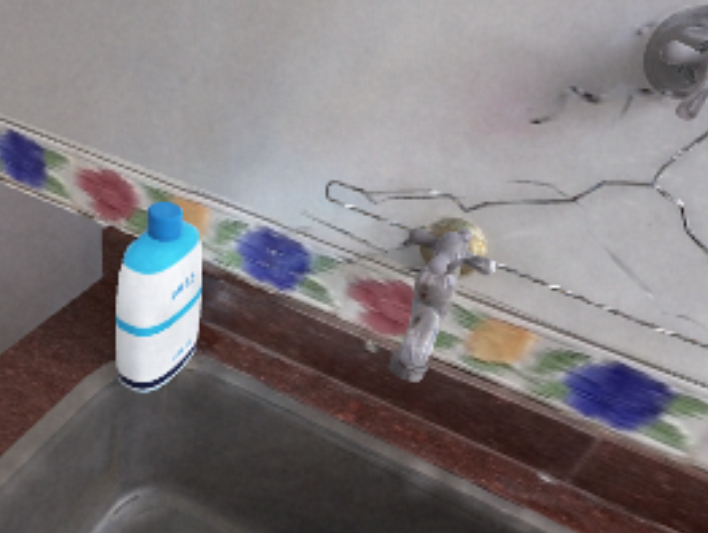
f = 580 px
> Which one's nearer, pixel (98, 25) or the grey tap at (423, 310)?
The grey tap at (423, 310)
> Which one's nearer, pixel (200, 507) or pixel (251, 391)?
Pixel (251, 391)
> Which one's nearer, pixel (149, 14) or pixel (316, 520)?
Pixel (149, 14)
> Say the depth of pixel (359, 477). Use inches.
23.9 in
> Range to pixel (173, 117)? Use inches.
22.6 in
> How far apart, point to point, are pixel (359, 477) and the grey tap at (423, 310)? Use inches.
10.1 in
